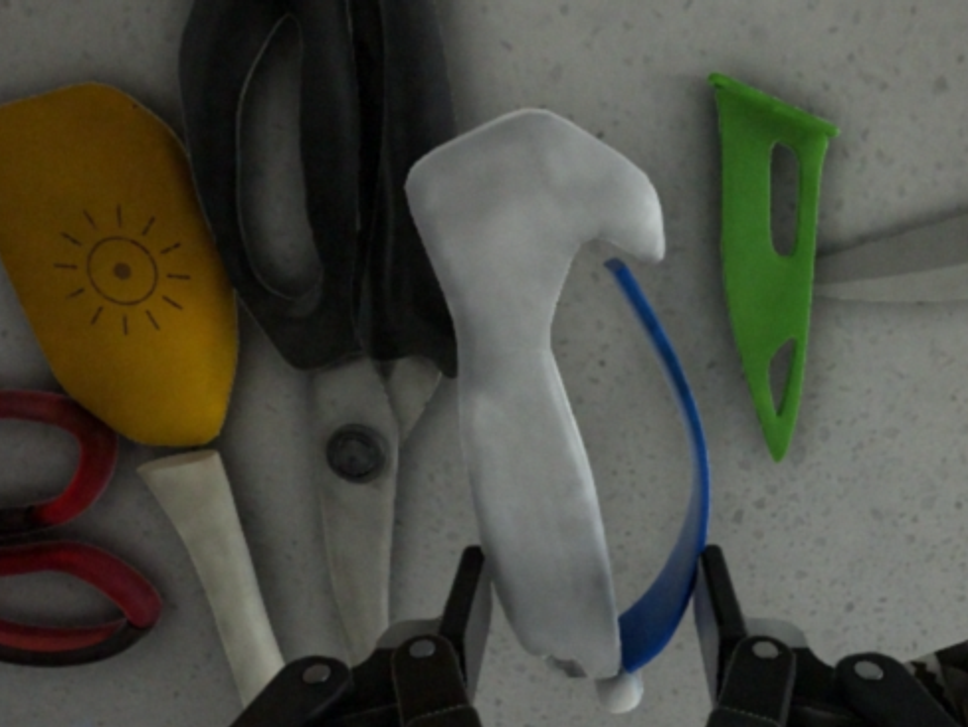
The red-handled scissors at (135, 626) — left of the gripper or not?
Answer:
yes
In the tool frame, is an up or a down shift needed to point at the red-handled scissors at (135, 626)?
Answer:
down
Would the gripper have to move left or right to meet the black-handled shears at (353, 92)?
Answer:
left
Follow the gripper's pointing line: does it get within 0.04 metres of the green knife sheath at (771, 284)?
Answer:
no
